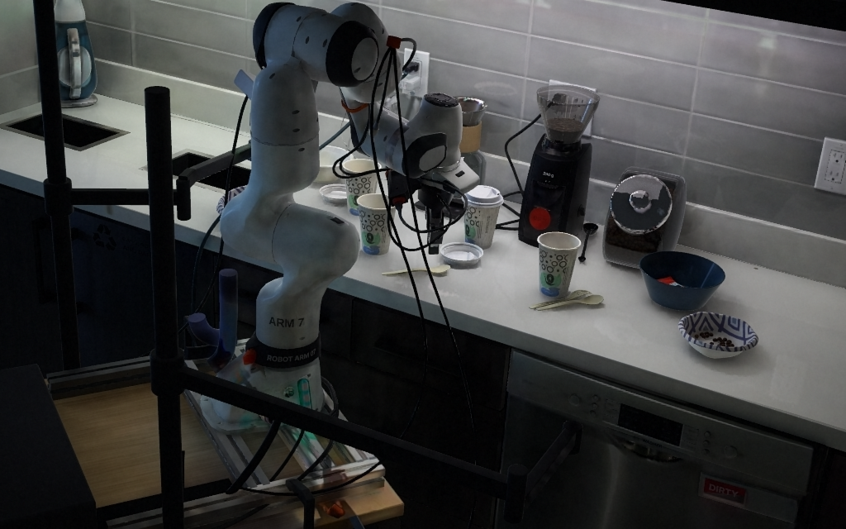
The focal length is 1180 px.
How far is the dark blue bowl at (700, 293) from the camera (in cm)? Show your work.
True size ≈ 15.8 cm
Edges: (644, 281), (722, 281)
Size in pixels = 722 - 644 = 78 px
Depth = focal length × true size / size in pixels = 1180 × 15.8 / 78 = 239.0 cm
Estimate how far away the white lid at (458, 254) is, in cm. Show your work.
True size ≈ 9.2 cm
Edges: (441, 254), (483, 254)
Size in pixels = 483 - 441 = 42 px
Depth = focal length × true size / size in pixels = 1180 × 9.2 / 42 = 258.5 cm
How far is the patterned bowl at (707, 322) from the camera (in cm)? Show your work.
True size ≈ 14.4 cm
Edges: (680, 330), (757, 342)
Size in pixels = √((757 - 680)² + (342 - 330)²) = 78 px
Depth = focal length × true size / size in pixels = 1180 × 14.4 / 78 = 217.8 cm
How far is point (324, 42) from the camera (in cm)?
183.7
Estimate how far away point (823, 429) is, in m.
2.037
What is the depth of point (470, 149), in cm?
276.4
